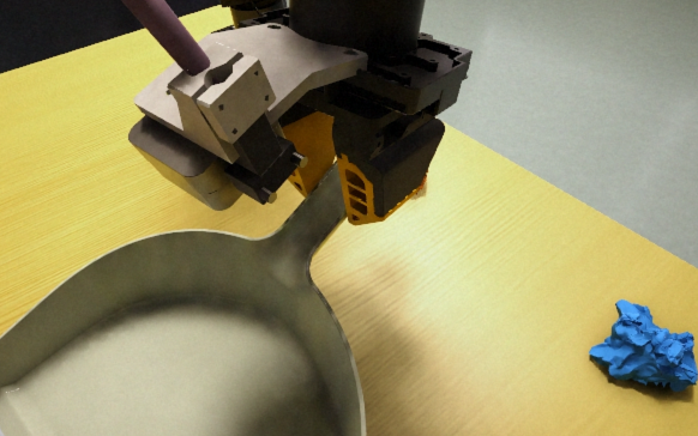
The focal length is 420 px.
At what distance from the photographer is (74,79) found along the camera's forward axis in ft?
1.78

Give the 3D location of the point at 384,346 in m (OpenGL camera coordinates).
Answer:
(0.022, -0.082, -0.270)

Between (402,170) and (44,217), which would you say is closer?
(402,170)

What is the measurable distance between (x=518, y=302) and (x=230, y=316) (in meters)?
0.19

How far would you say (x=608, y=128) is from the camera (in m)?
1.59

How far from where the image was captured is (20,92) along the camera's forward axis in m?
0.53

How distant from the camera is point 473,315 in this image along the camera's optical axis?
281 millimetres

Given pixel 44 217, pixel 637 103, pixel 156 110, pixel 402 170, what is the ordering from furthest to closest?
pixel 637 103
pixel 44 217
pixel 402 170
pixel 156 110

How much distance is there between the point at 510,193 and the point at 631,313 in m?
0.14

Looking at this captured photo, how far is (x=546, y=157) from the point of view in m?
1.50

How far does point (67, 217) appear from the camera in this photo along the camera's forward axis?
14.43 inches

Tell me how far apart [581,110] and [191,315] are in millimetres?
1805

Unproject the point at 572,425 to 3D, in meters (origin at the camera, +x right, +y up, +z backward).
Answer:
(0.121, -0.112, -0.233)

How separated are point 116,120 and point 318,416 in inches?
16.05

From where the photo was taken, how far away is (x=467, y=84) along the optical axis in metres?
1.86

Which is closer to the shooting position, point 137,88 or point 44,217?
point 44,217

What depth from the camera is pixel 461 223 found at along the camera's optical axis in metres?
0.34
